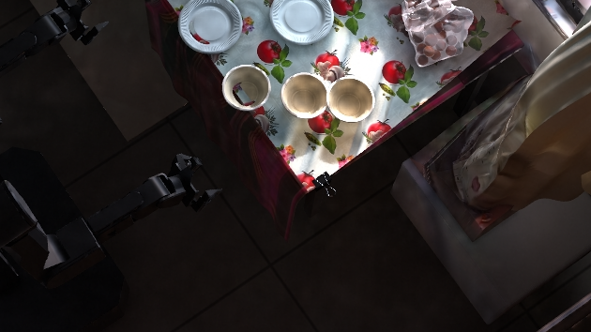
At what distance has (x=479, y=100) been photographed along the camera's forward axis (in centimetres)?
444.5

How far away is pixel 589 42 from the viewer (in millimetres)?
2971

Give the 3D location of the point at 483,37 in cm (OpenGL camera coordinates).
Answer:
(54.1, 37.1, -379.4)

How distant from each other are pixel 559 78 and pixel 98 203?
70.31 inches

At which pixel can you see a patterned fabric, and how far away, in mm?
(469, 132), 3884 mm

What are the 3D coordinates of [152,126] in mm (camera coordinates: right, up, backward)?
(-480, 134, -4424)

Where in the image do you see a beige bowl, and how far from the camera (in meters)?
[310,93], 3.733 meters

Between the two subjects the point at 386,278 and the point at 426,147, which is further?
the point at 386,278

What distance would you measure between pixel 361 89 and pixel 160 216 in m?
0.965

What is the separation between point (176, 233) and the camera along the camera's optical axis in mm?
4328

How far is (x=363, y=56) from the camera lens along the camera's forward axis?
148.57 inches

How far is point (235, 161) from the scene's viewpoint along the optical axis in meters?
4.187

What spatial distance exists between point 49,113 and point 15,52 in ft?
3.456

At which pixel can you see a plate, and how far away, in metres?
(222, 18), 3.786 metres

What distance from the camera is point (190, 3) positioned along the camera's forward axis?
3.782 m

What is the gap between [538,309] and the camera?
14.125 feet

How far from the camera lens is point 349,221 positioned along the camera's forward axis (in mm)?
4361

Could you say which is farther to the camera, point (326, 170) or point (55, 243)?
point (326, 170)

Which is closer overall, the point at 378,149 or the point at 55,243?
the point at 55,243

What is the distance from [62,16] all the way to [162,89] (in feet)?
3.395
